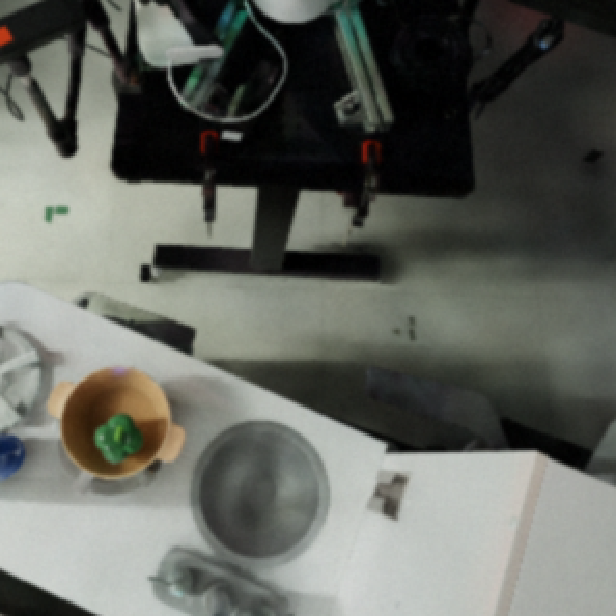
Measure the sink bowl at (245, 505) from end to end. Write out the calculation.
Real size ≈ 16.5 cm
Edges: (190, 494), (329, 494)
Size in pixels = 329 − 190 = 139 px
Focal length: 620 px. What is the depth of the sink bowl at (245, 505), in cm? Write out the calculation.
Distance = focal length × real size / size in pixels = 620 × 16.5 / 139 = 73.6 cm
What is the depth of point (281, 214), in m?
1.314
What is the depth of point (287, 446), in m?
0.790
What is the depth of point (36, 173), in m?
1.826
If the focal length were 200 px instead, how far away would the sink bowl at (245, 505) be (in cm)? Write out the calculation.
Distance = focal length × real size / size in pixels = 200 × 16.5 / 139 = 23.7 cm
